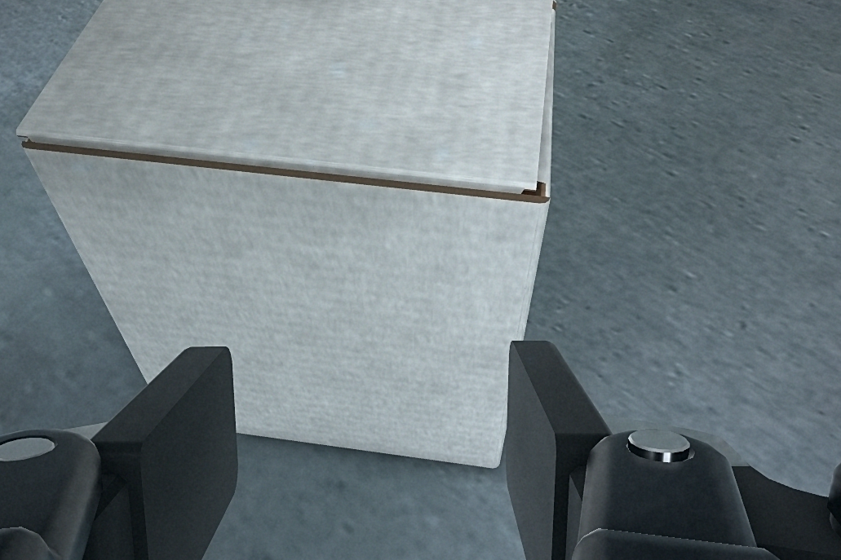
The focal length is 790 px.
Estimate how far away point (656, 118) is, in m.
0.429
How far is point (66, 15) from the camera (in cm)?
48.9
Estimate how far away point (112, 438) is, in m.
0.075
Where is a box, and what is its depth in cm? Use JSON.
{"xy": [411, 125], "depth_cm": 20.1}
